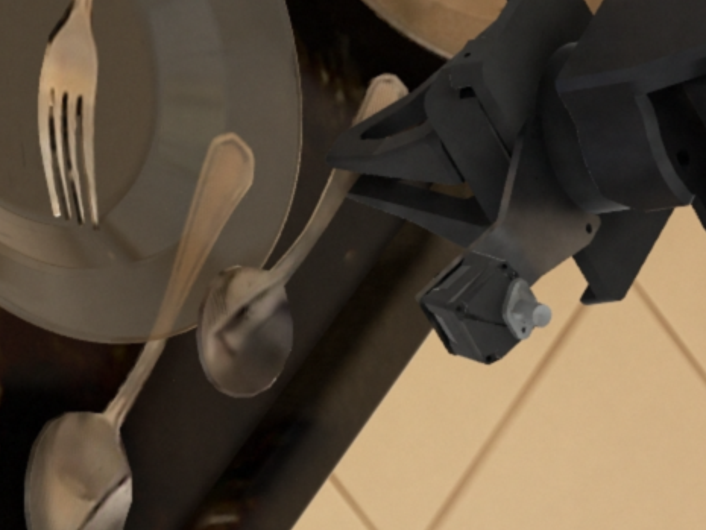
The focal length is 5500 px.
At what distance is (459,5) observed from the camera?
6.481ft

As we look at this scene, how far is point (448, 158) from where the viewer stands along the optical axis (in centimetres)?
179.7

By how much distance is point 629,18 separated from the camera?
177.3cm

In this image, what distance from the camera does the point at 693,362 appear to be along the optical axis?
3345 millimetres

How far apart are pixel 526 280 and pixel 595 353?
4.975 ft

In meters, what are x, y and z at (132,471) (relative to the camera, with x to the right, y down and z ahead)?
(-0.073, 0.069, 1.832)

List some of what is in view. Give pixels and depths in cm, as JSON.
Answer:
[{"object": "steel fork", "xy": [78, 44], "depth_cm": 184.9}, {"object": "table spoon", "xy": [64, 501], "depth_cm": 180.2}]

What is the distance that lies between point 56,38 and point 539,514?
1.40 metres

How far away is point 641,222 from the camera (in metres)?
1.83

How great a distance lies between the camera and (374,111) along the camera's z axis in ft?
6.19

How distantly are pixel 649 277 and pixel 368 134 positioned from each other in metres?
1.49

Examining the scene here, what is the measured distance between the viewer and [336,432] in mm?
1878

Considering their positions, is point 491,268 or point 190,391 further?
point 190,391

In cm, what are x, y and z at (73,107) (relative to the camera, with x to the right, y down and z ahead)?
(-9.4, -5.3, 184.8)

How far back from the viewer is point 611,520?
10.673 feet

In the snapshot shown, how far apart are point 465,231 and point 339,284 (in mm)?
113
